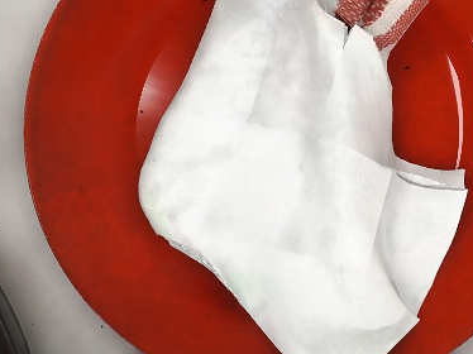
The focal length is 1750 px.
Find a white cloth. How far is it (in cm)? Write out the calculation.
Position in the image: (253, 134)
Opposite edges: (184, 78), (466, 195)
Apparent size = √((466 - 184)² + (195 - 78)²) = 305 px
Physical size ≈ 14.6 cm
Distance = focal length × physical size / apparent size = 1750 × 14.6 / 305 = 83.8 cm
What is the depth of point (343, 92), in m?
0.796
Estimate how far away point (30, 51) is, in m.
0.859
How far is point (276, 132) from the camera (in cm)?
81.6
